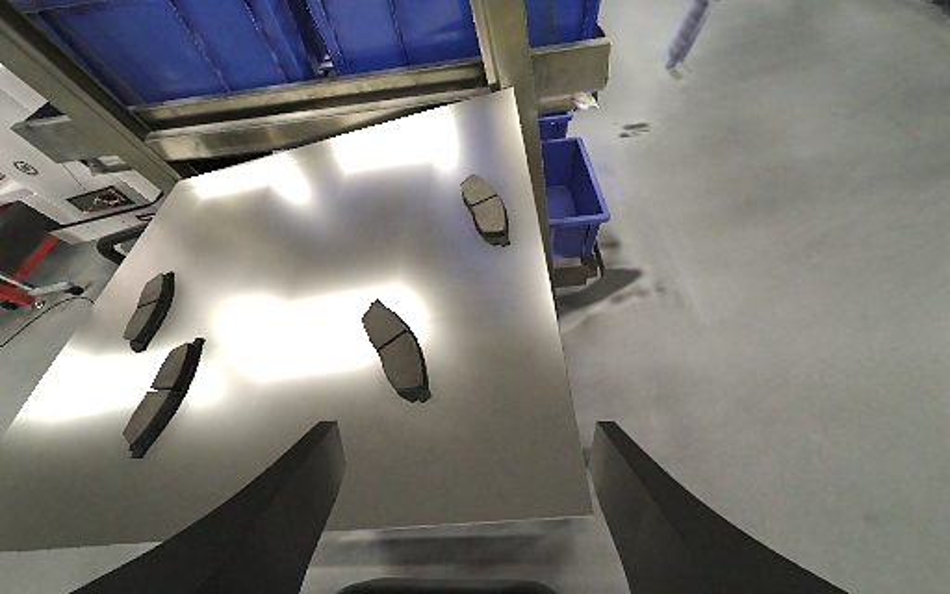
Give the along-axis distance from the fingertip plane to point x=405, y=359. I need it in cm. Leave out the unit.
15.7
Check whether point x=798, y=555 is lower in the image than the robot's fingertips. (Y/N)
Y
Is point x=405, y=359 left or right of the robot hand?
left
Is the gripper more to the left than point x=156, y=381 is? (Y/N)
N
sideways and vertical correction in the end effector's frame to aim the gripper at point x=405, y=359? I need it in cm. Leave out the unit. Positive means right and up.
(-5.6, -7.2)
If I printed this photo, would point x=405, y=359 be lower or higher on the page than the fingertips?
higher
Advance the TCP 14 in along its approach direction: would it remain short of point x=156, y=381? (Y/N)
N
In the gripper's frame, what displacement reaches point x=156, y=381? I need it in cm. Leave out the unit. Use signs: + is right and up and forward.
(-31.8, -12.5, 19.6)
